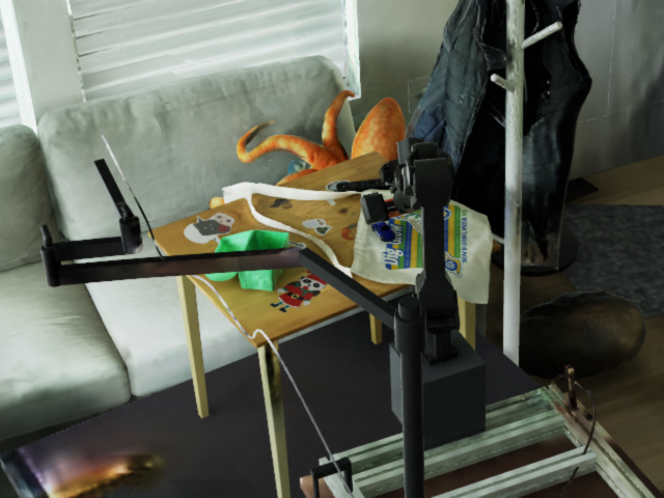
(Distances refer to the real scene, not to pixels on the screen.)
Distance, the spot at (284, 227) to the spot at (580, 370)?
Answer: 1.25 m
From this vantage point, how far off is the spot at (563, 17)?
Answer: 3.22 m
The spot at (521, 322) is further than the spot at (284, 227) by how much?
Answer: 0.95 m
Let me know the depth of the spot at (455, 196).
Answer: 3.41 m
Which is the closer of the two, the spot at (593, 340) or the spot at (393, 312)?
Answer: the spot at (393, 312)
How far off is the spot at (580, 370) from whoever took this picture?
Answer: 4.05 m
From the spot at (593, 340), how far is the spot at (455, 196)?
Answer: 0.86 m
